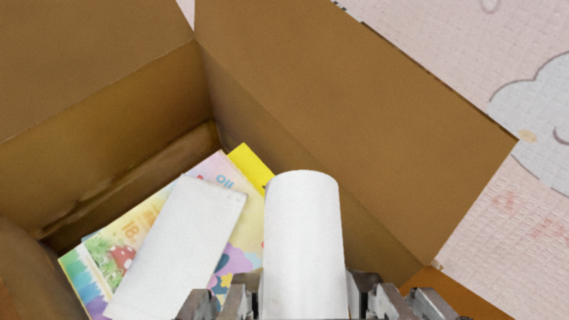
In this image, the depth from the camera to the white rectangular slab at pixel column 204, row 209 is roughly thirty-eight centimetres.
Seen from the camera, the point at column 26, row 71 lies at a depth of thirty-five centimetres.
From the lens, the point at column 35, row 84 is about thirty-six centimetres away.
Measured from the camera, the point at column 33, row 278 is thirty-seven centimetres away.
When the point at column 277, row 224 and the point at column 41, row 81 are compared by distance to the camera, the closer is the point at column 277, row 224.
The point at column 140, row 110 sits forty-four centimetres from the camera.
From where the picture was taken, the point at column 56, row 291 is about forty centimetres away.
